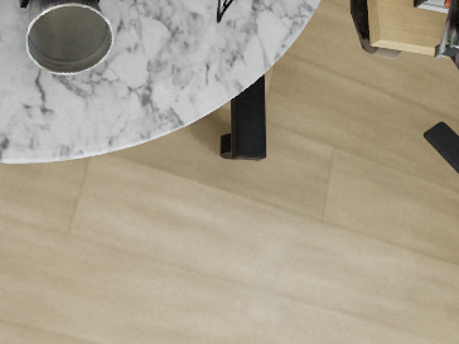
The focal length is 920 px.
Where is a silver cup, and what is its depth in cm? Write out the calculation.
Position in the image: (51, 38)
Edge pixels: (27, 25), (110, 25)
Size in pixels = 110 - 27 = 83 px
Real size ≈ 9.2 cm
Distance = focal length · real size / size in pixels = 920 · 9.2 / 83 = 102.0 cm
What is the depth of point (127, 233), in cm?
184.2
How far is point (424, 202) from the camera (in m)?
2.219
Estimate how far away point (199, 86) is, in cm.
118.2
